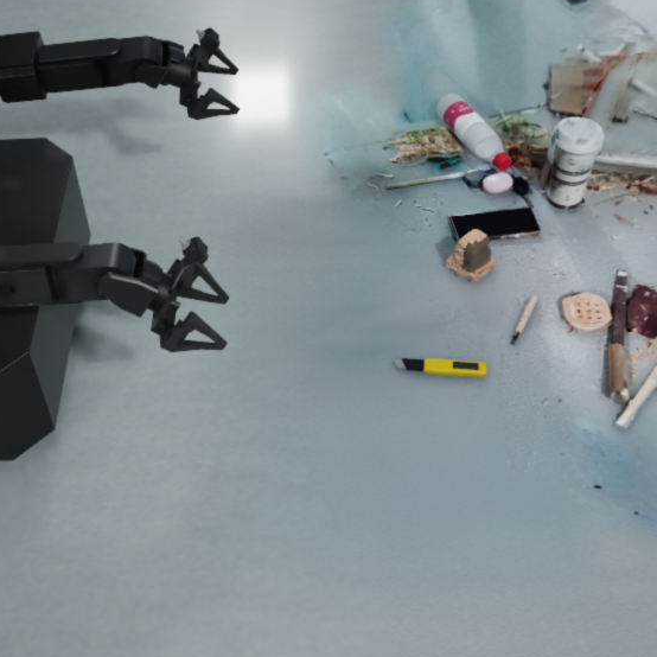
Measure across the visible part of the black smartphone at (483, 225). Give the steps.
True span: about 16.8 cm
Edge pixels: (453, 229), (536, 220)
Apparent span = sqrt((536 - 453)^2 + (229 - 220)^2) = 83 px
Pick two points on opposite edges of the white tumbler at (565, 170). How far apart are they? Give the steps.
True span: about 8.8 cm
Edge pixels: (544, 164), (588, 178)
Apparent span = sqrt((588 - 544)^2 + (178 - 164)^2) = 46 px
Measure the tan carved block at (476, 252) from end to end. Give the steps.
True span: about 9.1 cm
Edge pixels: (461, 276), (487, 237)
Apparent span = sqrt((487 - 461)^2 + (276 - 237)^2) = 47 px
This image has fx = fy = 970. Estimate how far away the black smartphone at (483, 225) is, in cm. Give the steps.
Depth = focal length * true span / apparent span = 970 * 16.8 / 83 = 196.3 cm
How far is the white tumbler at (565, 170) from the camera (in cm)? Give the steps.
Depth = focal length * true span / apparent span = 970 * 8.8 / 46 = 185.6 cm
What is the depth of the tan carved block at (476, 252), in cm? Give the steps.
Depth = focal length * true span / apparent span = 970 * 9.1 / 47 = 187.8 cm
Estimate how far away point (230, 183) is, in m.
2.141
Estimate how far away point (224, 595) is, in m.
1.464
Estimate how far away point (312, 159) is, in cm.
217.4
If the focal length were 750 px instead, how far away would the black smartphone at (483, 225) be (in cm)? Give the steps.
Depth = focal length * true span / apparent span = 750 * 16.8 / 83 = 151.8 cm
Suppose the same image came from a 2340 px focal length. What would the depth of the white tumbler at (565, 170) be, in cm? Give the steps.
Depth = focal length * true span / apparent span = 2340 * 8.8 / 46 = 447.7 cm
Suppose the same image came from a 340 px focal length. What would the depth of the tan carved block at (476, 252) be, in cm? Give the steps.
Depth = focal length * true span / apparent span = 340 * 9.1 / 47 = 65.8 cm
